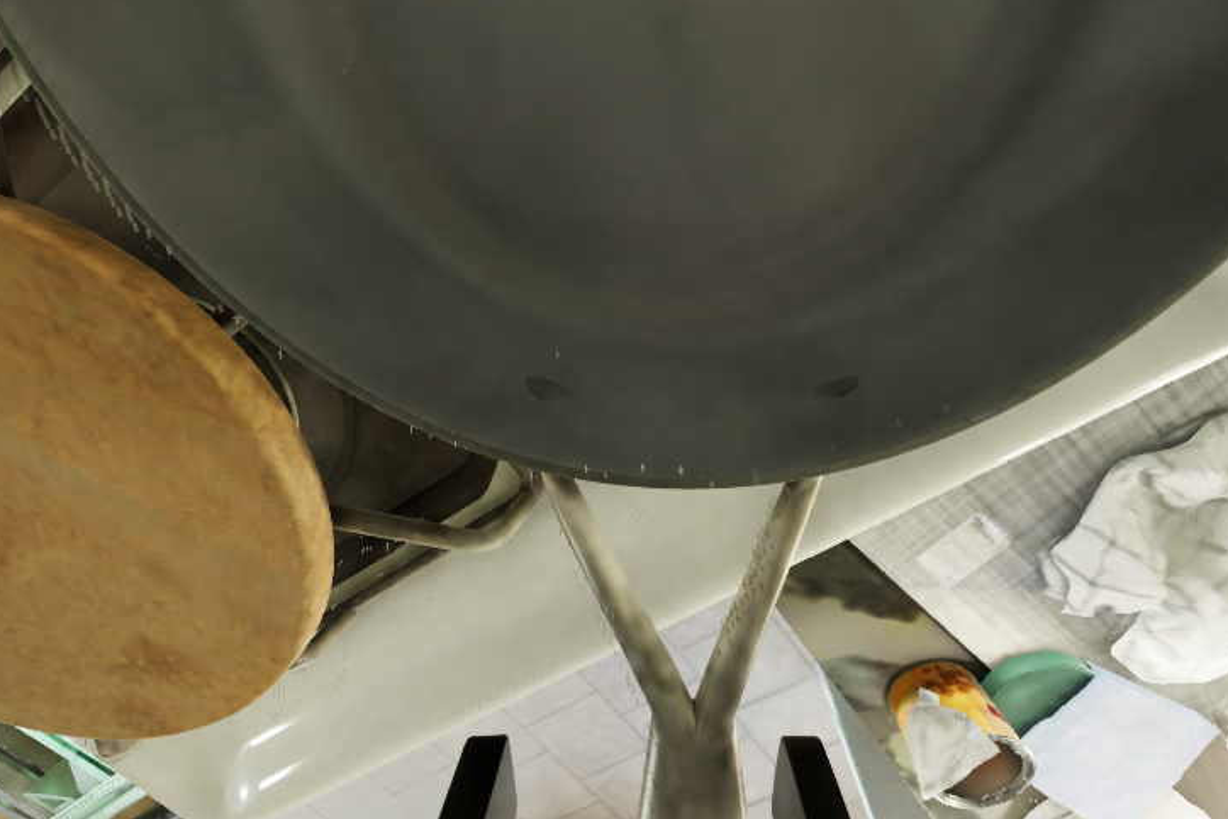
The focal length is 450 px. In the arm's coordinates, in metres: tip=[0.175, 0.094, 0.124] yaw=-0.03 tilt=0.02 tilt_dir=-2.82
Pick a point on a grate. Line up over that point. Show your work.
Grate: pixel (375, 523)
Where the gripper would land: (646, 483)
Offset right in the picture: about -0.085 m
Offset up in the picture: about 0.006 m (measured parallel to the ground, though from here the point appears below the landing spot)
Picture right, in the arm's axes = (cos(yaw), sin(yaw)) = (cos(-0.03), sin(-0.03)) = (1.000, -0.030)
Picture up, in the arm's axes = (-sin(yaw), cos(yaw)) = (0.030, 1.000)
Move = offset right * picture right + offset up * picture up = -0.085 * (1.000, -0.030) + 0.006 * (0.030, 1.000) = (-0.085, 0.009) m
Target = tip + move = (0.175, 0.094) + (-0.085, 0.009) = (0.090, 0.103) m
Length of the move = sqrt((-0.085)^2 + 0.009^2) = 0.085 m
Lined up before the move (within 0.02 m)? 0.085 >= 0.02, so no
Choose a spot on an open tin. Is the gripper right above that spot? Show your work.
Open tin: pixel (933, 723)
Where the gripper would land: (646, 483)
Offset right in the picture: about 0.236 m
Offset up in the picture: about -0.289 m
Picture right, in the arm's axes = (cos(yaw), sin(yaw)) = (cos(-0.03), sin(-0.03)) = (1.000, -0.030)
Picture up, in the arm's axes = (-sin(yaw), cos(yaw)) = (0.030, 1.000)
Move = offset right * picture right + offset up * picture up = 0.236 * (1.000, -0.030) + (-0.289) * (0.030, 1.000) = (0.227, -0.296) m
Target = tip + move = (0.175, 0.094) + (0.227, -0.296) = (0.402, -0.202) m
Length of the move = sqrt(0.227^2 + (-0.296)^2) = 0.373 m
Lined up (within 0.02 m)? 0.373 >= 0.02, so no
